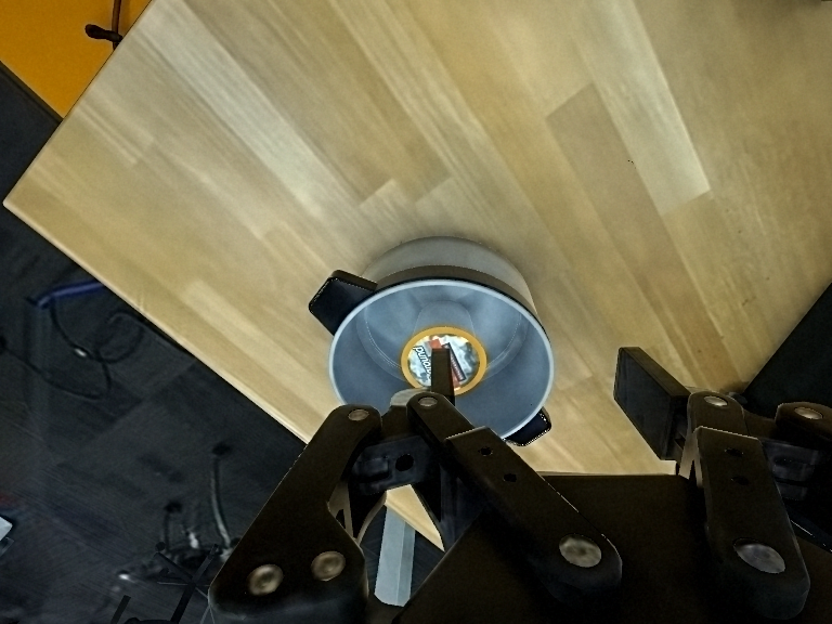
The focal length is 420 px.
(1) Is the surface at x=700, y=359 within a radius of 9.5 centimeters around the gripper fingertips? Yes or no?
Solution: No
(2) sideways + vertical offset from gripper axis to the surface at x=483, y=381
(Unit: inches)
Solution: Aligning the claw with the surface at x=483, y=381 in the gripper's frame takes 0.1 inches to the left and 2.8 inches down.
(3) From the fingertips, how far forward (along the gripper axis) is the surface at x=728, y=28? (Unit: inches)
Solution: 3.0 inches more.
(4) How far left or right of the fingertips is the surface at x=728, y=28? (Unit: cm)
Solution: It comes to 9.2 centimeters to the right.
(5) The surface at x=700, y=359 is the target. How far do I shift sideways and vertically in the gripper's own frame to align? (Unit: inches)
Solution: The gripper should go 5.7 inches to the right and 2.0 inches down.
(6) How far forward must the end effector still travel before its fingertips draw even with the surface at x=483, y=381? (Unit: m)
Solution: That'd be 0.119 meters.
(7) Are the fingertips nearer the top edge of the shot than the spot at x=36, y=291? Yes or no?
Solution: No.
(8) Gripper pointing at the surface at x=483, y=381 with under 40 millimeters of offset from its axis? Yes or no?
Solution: No
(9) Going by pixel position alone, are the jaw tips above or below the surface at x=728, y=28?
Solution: In the picture, the jaw tips are below the surface at x=728, y=28.
